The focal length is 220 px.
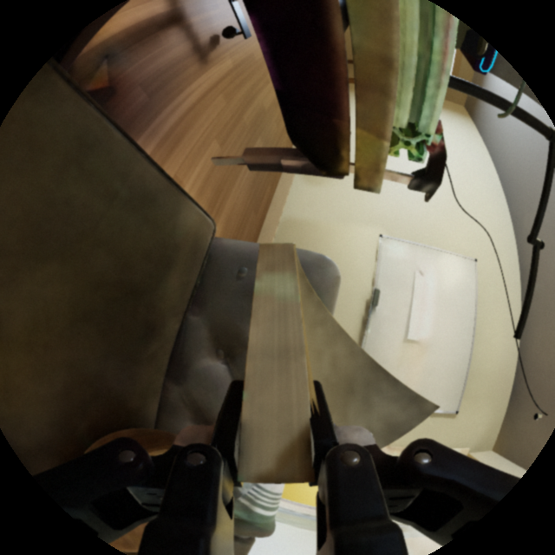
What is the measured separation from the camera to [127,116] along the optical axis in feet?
1.576

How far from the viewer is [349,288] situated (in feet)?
4.825

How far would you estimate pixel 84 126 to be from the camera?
0.129 meters

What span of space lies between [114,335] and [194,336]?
159 millimetres

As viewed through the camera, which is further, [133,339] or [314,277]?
[314,277]

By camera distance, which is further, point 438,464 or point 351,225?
point 351,225

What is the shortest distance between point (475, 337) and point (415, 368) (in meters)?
0.575

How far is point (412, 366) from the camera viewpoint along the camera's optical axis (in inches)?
46.63

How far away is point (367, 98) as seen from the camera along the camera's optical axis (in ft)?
0.333

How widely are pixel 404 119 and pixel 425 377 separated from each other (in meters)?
1.584

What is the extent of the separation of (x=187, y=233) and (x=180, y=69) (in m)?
0.898

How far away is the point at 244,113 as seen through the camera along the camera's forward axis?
1.111 m

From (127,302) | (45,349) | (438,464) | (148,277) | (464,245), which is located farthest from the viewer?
(464,245)

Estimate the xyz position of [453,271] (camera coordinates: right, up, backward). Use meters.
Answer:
(1.348, 0.043, -1.281)

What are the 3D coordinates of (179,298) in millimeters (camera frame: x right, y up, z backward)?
(-172, -37, -356)

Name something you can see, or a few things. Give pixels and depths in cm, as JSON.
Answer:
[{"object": "paperback book", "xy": [280, 349], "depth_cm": 7.7}]

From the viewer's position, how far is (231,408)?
61mm

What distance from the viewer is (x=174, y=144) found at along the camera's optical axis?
73.3 cm
